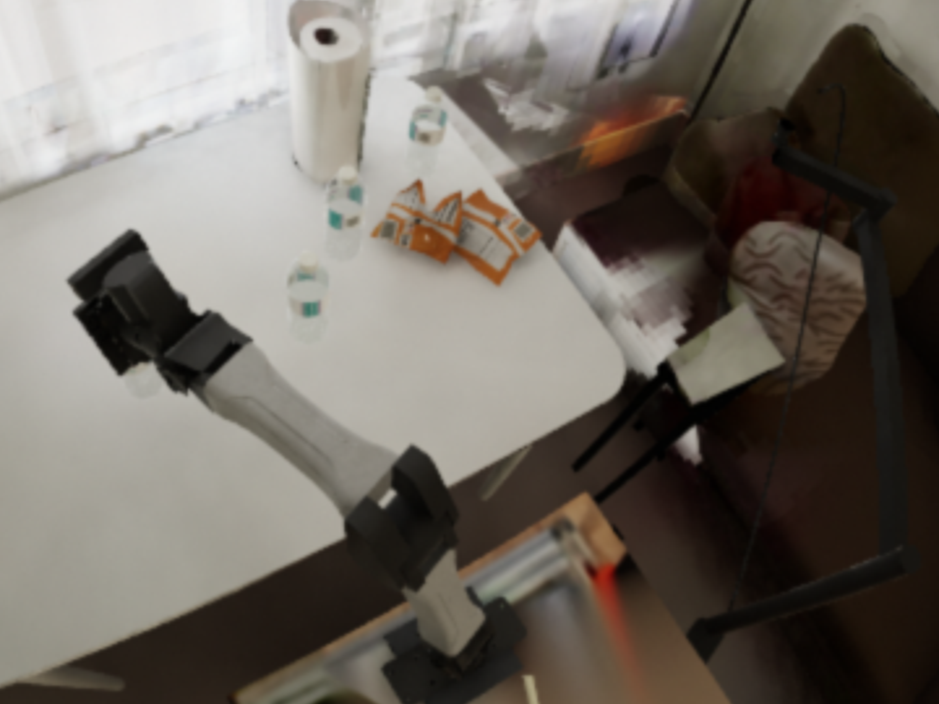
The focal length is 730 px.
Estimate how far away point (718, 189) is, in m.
1.81
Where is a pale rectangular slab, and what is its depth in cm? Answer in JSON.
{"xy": [744, 340], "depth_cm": 142.4}
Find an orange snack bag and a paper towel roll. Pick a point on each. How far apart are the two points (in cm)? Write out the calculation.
Orange snack bag: at (413, 217), depth ≈ 119.5 cm
Paper towel roll: at (327, 102), depth ≈ 111.8 cm
Difference in the image plane ≈ 22.1 cm
Depth difference = 119.5 - 111.8 = 7.7 cm
Distance = sqrt(difference in the image plane^2 + depth difference^2) = sqrt(22.1^2 + 7.7^2) = 23.4 cm
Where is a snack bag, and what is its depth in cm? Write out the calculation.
Pixel: (486, 243)
Edges: (461, 215), (518, 257)
Size in the image = sqrt((518 - 461)^2 + (257 - 215)^2) = 71 px
Physical size ≈ 12.1 cm
Distance = focal length * physical size / size in the image = 730 * 12.1 / 71 = 124.4 cm
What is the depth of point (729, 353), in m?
1.40
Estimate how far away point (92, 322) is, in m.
0.77
